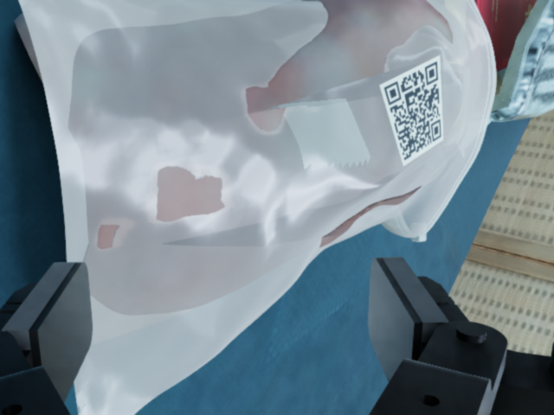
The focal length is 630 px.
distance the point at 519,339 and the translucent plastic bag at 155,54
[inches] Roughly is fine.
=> about 33 inches
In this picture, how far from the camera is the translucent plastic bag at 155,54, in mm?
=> about 231 millimeters
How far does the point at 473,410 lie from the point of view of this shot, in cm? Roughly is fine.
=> about 8 centimeters
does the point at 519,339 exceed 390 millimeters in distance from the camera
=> yes
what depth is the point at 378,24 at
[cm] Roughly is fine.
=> about 29 centimeters
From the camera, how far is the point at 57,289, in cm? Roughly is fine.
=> about 13 centimeters
